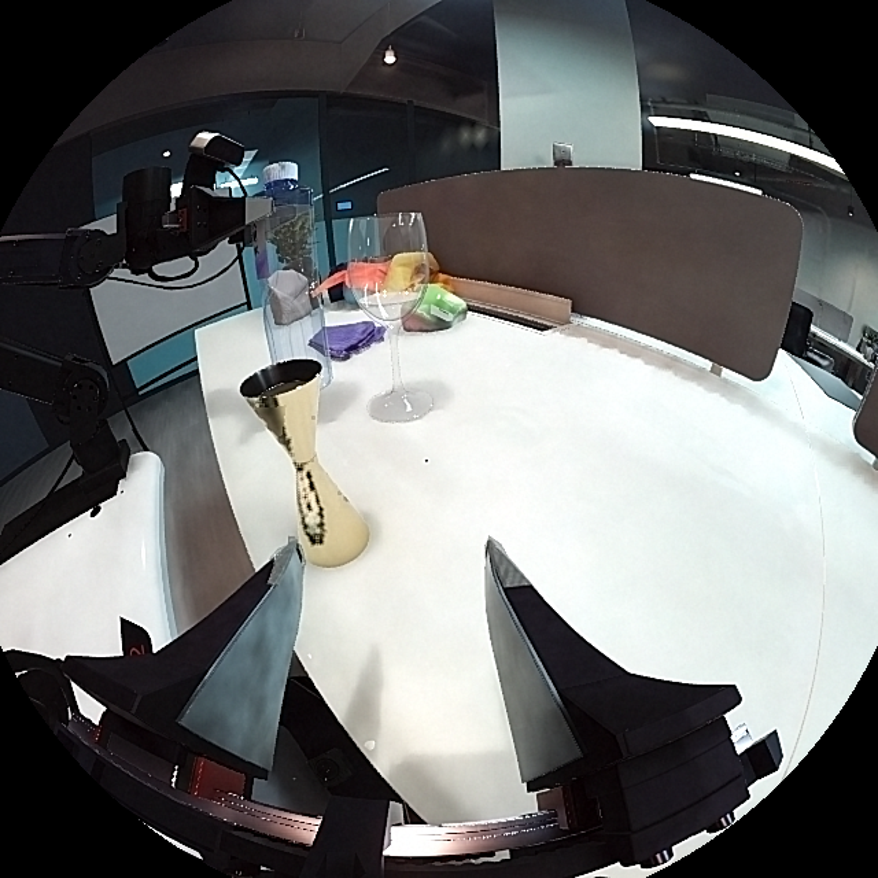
Input: Determine if the end effector, advanced 200 mm along its pointing direction, would still be short of the gold jigger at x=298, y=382.
Output: nope
Input: how do i move the hand so it points straight at the gold jigger, left/right and up/down
Output: 56 mm left / 34 mm up
Input: How far must the jaws travel forward to reach the level of the clear stemmed glass at x=387, y=284?
Output: 214 mm
Input: Left of the end effector or right of it, where's the clear water bottle at x=288, y=290?
Output: left
